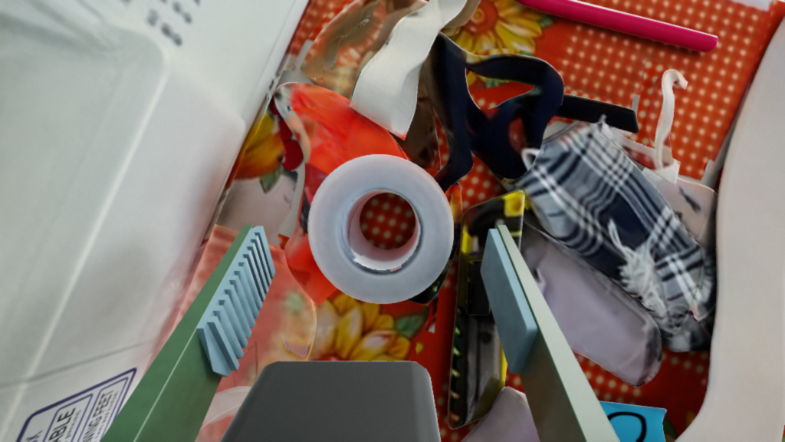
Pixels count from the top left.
does the gripper's pointing line pass within 30 millimetres of the dark navy strap at (517, 126)
True or false?
Answer:
false
If I wanted my jaws lined up with the pink marker pen, how far would I slide sideways (mm)?
Answer:
right by 180 millimetres
To grab the plaid fabric at (632, 232), do I steer left or right?
Answer:
right
From the TCP, which is closer: pixel (511, 103) or the white curved strip at (661, 173)?
Answer:
pixel (511, 103)
